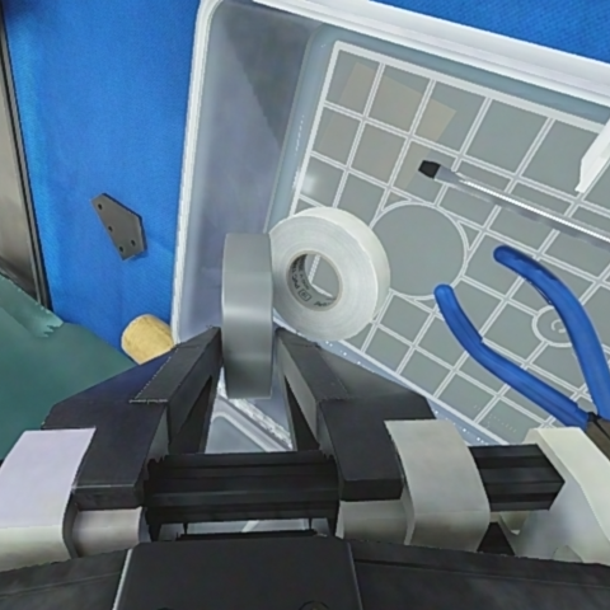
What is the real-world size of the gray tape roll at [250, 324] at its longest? 6.8 cm
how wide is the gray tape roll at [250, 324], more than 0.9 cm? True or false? true
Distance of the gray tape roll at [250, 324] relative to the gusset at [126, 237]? 23.1 cm
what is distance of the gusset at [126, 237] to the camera 33.7 cm
